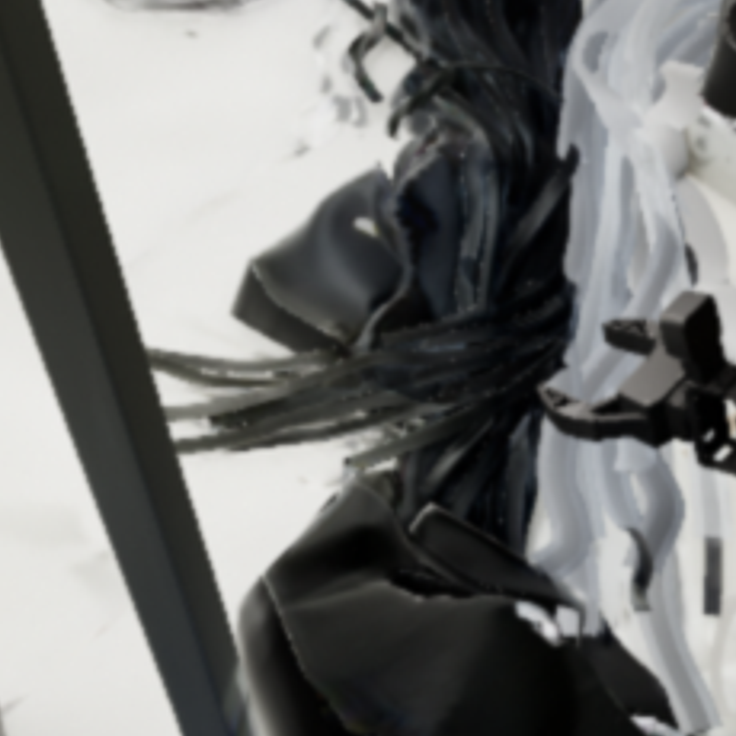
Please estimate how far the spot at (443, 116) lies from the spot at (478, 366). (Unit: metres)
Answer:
Approximately 0.44 m.
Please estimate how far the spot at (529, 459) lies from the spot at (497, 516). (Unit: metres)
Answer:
Approximately 0.09 m.
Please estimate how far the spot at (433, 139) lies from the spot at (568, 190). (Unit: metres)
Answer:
Approximately 0.18 m.
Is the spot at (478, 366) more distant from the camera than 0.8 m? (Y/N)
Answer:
Y.
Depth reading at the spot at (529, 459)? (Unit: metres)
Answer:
I'd say 1.83 m.
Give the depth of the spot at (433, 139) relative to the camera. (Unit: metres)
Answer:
2.07 m, roughly.
